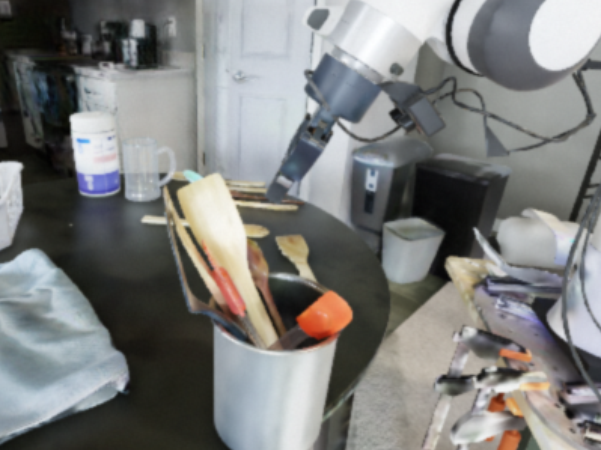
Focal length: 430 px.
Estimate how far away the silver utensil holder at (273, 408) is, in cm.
46.1
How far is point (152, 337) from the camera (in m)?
0.649
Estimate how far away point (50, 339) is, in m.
0.611
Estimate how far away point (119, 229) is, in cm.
98.5
